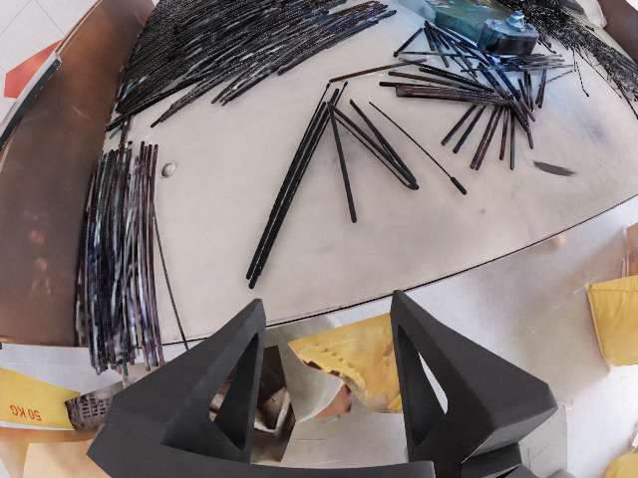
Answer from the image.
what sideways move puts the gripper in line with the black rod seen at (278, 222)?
left 1.3 inches
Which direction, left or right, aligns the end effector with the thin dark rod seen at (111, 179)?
left
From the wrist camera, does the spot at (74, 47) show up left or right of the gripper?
left
